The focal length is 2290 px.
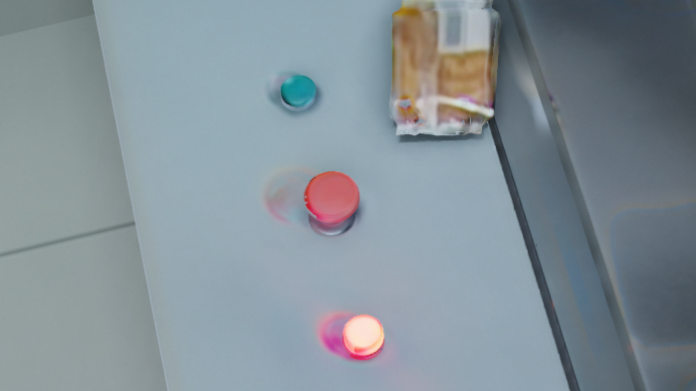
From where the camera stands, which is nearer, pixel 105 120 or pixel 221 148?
pixel 221 148

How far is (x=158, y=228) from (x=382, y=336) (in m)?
0.184

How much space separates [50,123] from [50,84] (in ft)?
0.176

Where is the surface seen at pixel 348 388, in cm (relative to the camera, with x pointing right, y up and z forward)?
(0.0, -12.7, 150.9)

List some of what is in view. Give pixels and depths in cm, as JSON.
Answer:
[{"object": "wrapped bread packet", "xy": [449, 74], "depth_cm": 160.1}, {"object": "red stop button", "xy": [333, 200], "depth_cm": 154.5}]

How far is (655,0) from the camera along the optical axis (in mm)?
1604

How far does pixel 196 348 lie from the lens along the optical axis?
1531mm

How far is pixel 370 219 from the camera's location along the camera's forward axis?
1574 mm

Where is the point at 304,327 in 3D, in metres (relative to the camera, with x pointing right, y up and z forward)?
(-0.029, -0.089, 1.534)

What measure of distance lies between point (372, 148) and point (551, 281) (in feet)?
0.534

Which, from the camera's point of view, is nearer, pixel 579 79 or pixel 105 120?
pixel 579 79

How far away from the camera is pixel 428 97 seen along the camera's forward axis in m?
1.593

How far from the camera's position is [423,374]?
1510mm

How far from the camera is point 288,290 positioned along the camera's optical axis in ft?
5.085

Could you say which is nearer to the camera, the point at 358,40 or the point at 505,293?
the point at 505,293

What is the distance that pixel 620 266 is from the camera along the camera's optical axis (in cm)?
149.7

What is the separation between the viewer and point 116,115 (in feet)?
5.357

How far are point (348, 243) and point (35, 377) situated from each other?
2.970 ft
